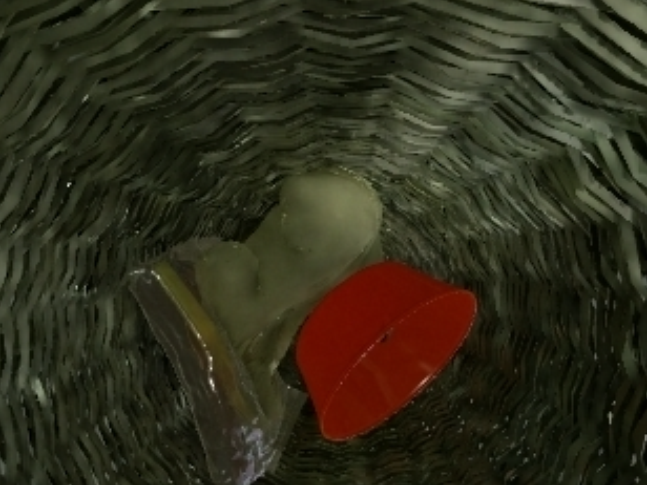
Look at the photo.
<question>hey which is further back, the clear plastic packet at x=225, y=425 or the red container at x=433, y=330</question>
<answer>The red container</answer>
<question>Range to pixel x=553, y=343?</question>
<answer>Around 18.6 cm</answer>
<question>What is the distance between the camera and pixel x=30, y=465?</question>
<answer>Around 14.0 cm</answer>
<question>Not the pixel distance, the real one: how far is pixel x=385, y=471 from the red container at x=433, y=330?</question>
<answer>Around 9.6 cm</answer>
